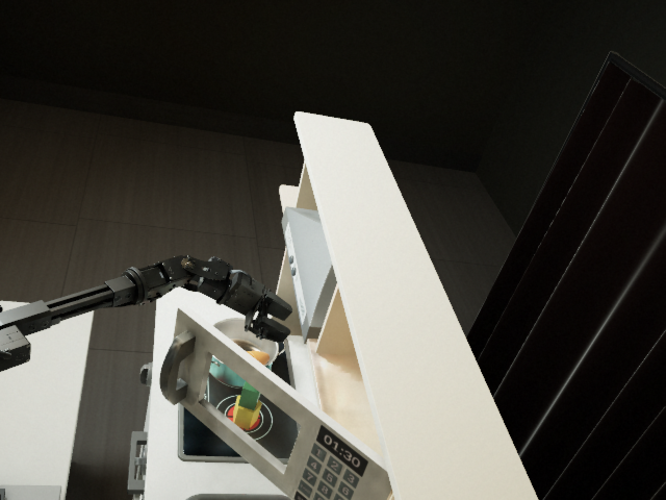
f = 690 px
the spot at pixel [129, 242] distance from lens	7.4 ft
direct distance the spot at pixel [71, 384]–the microwave door seen at [246, 392]	2.1 ft
estimated depth of the spot at pixel [93, 277]	6.8 ft
the spot at pixel [607, 252] depth value	5.3 ft
the microwave door seen at [246, 392] or the spot at pixel [470, 274] in front	The microwave door seen at [246, 392]
the spot at pixel [221, 169] camera distance	9.2 ft
